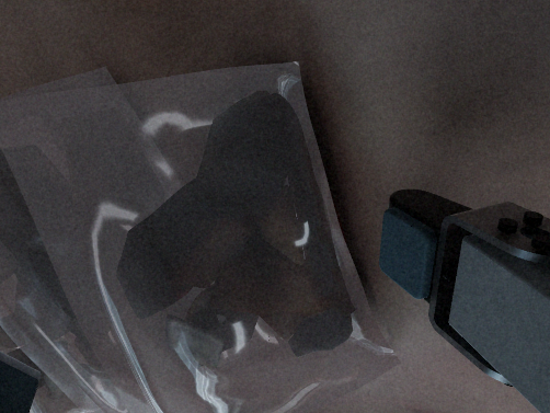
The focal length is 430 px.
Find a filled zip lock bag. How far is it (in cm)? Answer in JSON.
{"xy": [249, 305], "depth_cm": 14.2}
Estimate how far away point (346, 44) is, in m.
0.149
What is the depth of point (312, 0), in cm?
14.9
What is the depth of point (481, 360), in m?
0.105
